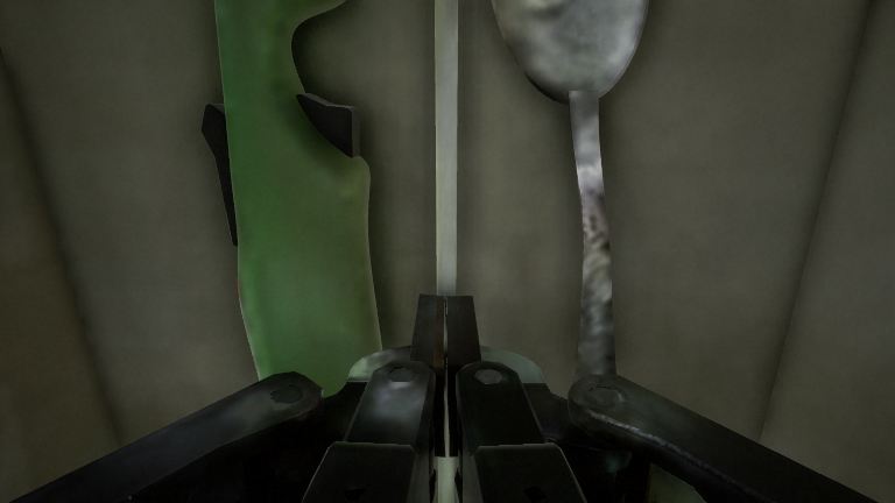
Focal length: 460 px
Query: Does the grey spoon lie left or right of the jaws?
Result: Right.
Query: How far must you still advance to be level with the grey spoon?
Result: ~19mm.
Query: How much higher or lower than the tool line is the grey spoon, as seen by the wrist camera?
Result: Up 75mm.
